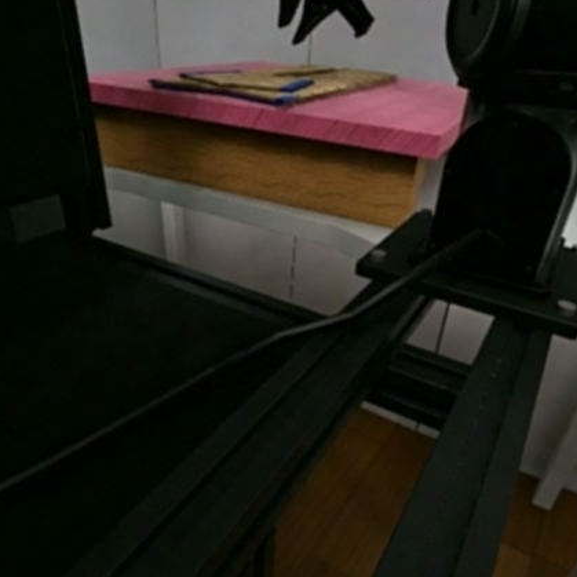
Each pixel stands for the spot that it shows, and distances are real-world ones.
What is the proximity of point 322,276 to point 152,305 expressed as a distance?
0.98m

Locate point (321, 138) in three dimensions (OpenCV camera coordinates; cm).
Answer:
(3.3, -14.1, 48.6)

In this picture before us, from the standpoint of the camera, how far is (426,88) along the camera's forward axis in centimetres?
75.1

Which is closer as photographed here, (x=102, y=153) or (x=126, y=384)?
(x=126, y=384)

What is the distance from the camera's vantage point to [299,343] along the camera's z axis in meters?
0.27

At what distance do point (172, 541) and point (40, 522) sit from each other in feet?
0.19

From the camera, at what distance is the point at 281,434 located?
174mm

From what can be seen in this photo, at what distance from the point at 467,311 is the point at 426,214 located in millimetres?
792

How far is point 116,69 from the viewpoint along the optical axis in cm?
123.4

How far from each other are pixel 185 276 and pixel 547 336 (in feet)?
0.77

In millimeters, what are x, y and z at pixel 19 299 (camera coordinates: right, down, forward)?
(-160, 8, 296)

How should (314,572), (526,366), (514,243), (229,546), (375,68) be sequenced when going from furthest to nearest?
1. (375,68)
2. (314,572)
3. (514,243)
4. (526,366)
5. (229,546)

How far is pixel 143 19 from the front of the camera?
1227 millimetres

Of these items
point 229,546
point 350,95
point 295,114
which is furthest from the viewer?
point 350,95

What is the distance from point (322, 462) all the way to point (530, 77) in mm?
1069

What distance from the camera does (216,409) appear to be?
0.717ft

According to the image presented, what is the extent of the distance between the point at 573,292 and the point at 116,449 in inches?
9.79

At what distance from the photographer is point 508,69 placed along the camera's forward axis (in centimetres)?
24.1

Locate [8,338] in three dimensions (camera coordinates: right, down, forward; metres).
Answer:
(-0.148, 0.027, 0.260)

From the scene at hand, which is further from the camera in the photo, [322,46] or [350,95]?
[322,46]

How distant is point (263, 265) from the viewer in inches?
53.26

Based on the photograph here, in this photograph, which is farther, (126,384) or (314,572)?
(314,572)

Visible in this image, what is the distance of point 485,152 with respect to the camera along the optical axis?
0.24 meters
